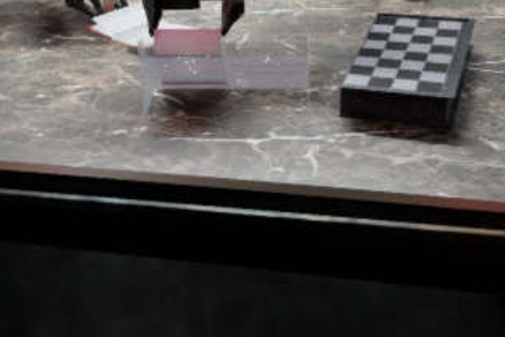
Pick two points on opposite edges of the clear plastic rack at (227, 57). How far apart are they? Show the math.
Physical size ≈ 20.4 cm
Edges: (140, 76), (308, 76)
Size in the image = 308 − 140 = 168 px
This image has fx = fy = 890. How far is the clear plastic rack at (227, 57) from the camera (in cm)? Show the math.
Depth = focal length × physical size ÷ size in the image = 890 × 20.4 ÷ 168 = 108.1 cm
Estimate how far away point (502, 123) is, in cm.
99.7
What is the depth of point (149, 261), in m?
2.100
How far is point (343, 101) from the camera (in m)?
1.043
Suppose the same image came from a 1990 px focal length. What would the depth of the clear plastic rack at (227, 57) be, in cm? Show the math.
Depth = focal length × physical size ÷ size in the image = 1990 × 20.4 ÷ 168 = 241.6 cm
